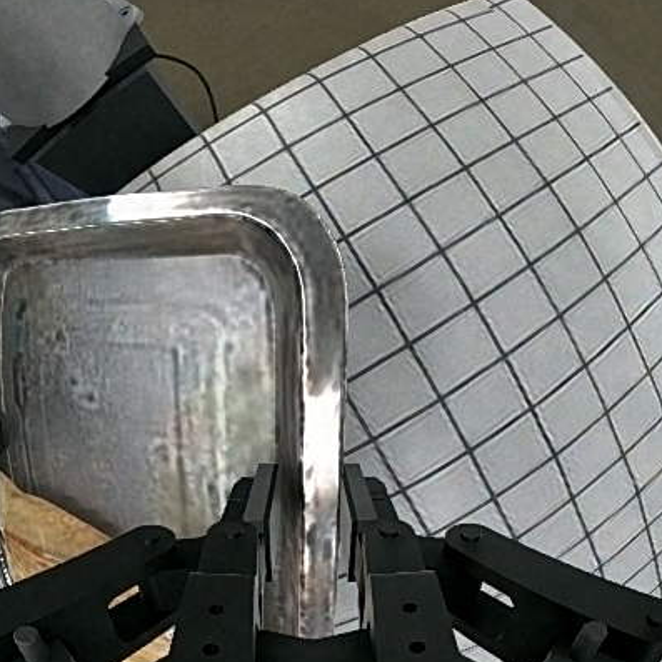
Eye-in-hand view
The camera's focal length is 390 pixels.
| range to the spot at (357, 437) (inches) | 9.0 |
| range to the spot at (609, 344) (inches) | 8.6 |
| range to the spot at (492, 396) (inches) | 8.8 |
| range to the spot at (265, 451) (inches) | 5.2 |
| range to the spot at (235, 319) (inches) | 5.1 |
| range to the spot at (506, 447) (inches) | 8.7 |
